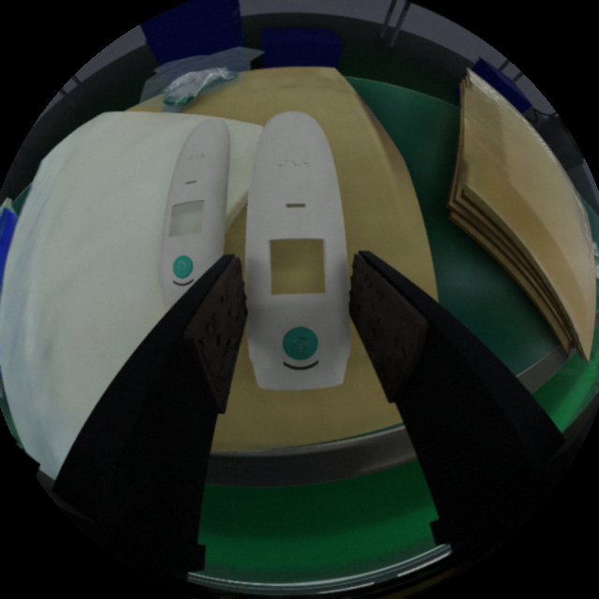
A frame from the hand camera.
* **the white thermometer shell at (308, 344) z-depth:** 7.3 cm.
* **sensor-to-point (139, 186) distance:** 11.1 cm.
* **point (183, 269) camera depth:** 9.9 cm.
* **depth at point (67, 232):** 10.6 cm.
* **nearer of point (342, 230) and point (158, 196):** Point (342, 230).
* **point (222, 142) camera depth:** 10.9 cm.
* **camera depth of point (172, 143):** 11.4 cm.
